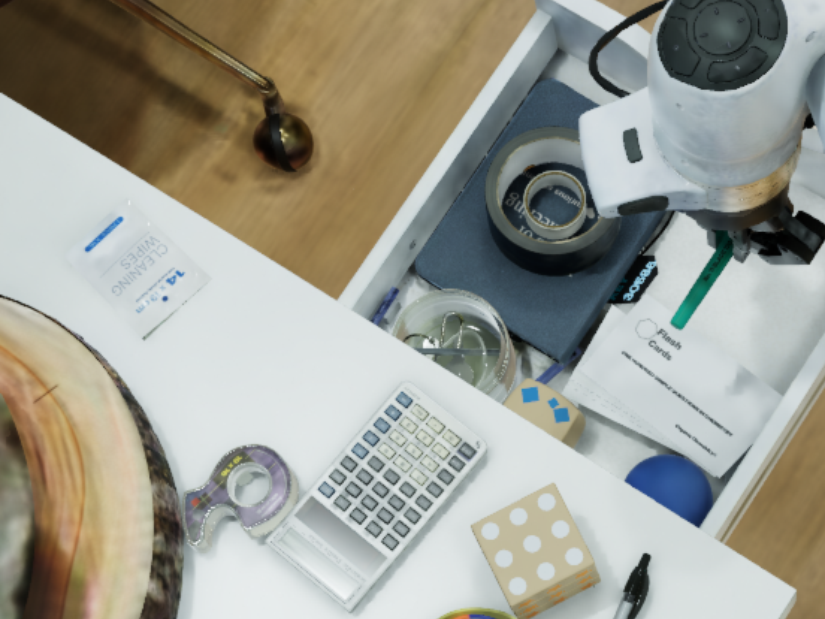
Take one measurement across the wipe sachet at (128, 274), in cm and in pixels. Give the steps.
Real size ≈ 5.6 cm
Edges: (104, 299), (168, 237)
Apparent size = √((168 − 104)² + (299 − 237)²) = 89 px
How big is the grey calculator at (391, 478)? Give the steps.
Real size ≈ 13.3 cm
Edges: (308, 577), (448, 412)
Apparent size = √((448 − 308)² + (577 − 412)²) = 216 px
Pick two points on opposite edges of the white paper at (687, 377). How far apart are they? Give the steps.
Real size ≈ 7.4 cm
Edges: (651, 425), (714, 344)
Apparent size = √((714 − 651)² + (425 − 344)²) = 103 px
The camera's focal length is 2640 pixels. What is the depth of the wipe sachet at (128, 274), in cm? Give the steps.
Depth = focal length × real size / apparent size = 2640 × 5.6 / 89 = 166.1 cm
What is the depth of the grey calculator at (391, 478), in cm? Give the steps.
Depth = focal length × real size / apparent size = 2640 × 13.3 / 216 = 162.6 cm
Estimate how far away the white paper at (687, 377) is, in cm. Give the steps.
Depth = focal length × real size / apparent size = 2640 × 7.4 / 103 = 189.7 cm
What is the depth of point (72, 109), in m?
2.519
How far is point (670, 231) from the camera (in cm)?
192.9
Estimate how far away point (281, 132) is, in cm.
243.8
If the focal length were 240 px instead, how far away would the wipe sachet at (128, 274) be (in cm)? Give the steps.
Depth = focal length × real size / apparent size = 240 × 5.6 / 89 = 15.1 cm
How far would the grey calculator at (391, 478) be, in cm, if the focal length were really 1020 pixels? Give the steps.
Depth = focal length × real size / apparent size = 1020 × 13.3 / 216 = 62.8 cm
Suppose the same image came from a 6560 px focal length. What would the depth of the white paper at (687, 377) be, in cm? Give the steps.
Depth = focal length × real size / apparent size = 6560 × 7.4 / 103 = 471.3 cm
